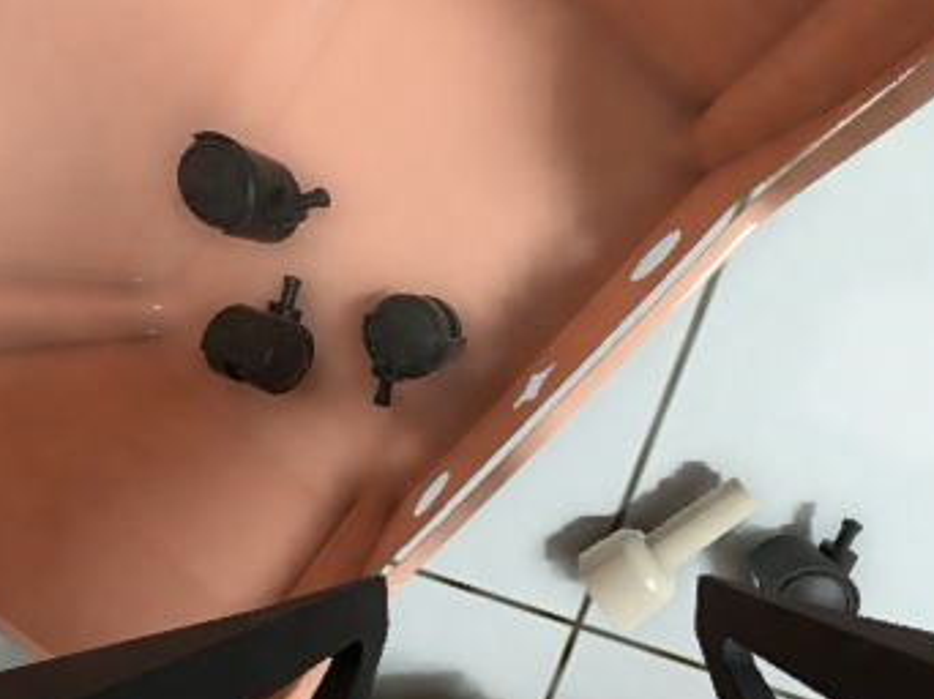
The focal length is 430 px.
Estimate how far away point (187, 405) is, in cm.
21.3
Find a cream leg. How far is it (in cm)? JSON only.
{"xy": [615, 585], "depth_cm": 19.5}
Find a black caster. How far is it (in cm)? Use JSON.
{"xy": [247, 329], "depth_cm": 18.8}
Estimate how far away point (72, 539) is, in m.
0.151
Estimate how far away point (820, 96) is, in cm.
11.9
